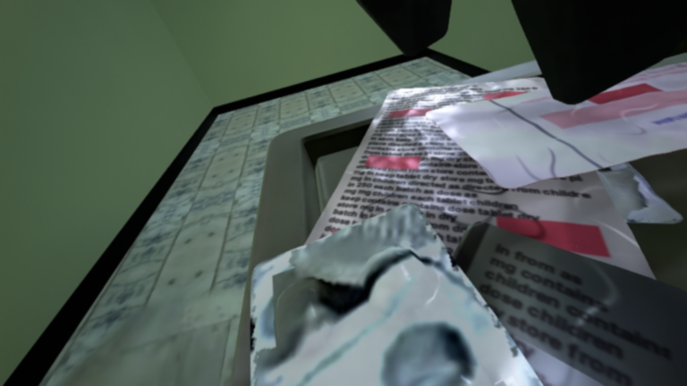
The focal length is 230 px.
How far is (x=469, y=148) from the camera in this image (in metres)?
0.067

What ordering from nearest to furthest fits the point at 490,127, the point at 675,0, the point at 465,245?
the point at 675,0
the point at 465,245
the point at 490,127

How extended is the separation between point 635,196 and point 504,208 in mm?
38

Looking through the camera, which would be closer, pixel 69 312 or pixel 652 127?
pixel 652 127

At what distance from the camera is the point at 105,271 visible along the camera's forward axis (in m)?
1.223

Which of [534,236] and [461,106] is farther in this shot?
[461,106]

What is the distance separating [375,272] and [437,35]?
0.079 m

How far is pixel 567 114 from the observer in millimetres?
74

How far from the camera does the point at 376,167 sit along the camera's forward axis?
0.086 metres

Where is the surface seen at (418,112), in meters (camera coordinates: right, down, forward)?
(0.035, -0.038, 0.110)

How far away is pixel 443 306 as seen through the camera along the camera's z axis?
1.59 inches

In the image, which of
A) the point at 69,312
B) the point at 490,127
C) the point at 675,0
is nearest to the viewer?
the point at 675,0

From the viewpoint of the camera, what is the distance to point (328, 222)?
0.071 m

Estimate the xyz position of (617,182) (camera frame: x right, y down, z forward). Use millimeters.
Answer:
(80, -3, 68)

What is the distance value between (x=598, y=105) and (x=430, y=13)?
2.51 inches

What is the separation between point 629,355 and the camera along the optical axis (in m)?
0.033

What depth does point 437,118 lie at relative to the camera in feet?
0.262

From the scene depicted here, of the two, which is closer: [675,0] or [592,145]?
[675,0]

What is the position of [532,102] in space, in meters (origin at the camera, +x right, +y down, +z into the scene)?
(0.067, -0.032, 0.083)

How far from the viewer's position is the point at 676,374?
3.1 centimetres

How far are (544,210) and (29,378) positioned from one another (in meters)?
1.624

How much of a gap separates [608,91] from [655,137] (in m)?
0.032

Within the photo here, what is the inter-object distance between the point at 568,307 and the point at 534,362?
0.037ft
